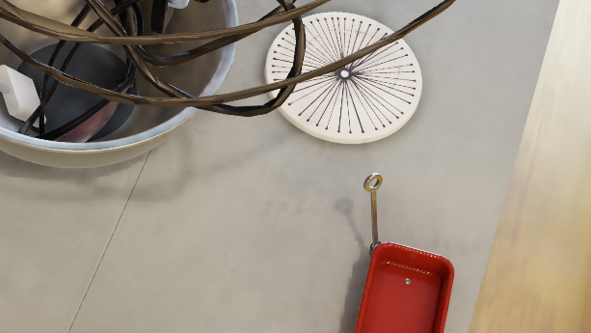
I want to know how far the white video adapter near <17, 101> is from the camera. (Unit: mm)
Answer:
993 mm
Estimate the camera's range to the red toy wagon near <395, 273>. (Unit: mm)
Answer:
962 mm
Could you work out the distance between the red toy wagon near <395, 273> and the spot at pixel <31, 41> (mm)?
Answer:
286 mm
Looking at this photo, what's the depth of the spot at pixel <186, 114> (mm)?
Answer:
945 mm
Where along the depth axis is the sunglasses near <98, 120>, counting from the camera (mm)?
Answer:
991 mm
